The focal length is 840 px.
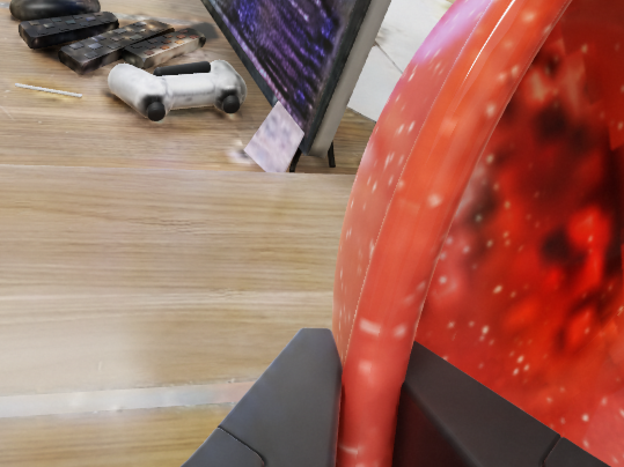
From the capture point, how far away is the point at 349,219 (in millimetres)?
119

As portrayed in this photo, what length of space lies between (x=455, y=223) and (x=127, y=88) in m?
0.826

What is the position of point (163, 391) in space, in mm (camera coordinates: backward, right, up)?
(-550, -98, -105)

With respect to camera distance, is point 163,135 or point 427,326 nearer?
point 427,326

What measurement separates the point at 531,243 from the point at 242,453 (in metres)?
0.114

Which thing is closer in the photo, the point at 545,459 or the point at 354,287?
the point at 545,459

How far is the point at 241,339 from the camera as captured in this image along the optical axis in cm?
60.4

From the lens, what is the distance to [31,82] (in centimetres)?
95.9

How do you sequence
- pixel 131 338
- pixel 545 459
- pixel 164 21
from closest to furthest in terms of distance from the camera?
pixel 545 459, pixel 131 338, pixel 164 21

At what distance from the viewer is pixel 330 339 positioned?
101mm

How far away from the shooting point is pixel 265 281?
661 mm

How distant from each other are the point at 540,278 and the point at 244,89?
83.5 centimetres

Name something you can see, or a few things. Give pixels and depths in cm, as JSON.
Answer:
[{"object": "white game controller", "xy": [164, 83], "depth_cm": 92.9}, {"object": "remote control", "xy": [190, 38], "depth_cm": 110.0}, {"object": "black computer mouse", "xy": [41, 8], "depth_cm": 106.3}]

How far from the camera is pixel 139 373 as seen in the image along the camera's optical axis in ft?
1.828

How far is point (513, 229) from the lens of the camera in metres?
0.166

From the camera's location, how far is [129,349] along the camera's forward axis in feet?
1.877

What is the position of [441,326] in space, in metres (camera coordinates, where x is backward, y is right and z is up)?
(-0.165, 0.025, -0.018)

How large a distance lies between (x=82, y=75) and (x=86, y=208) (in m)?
0.367
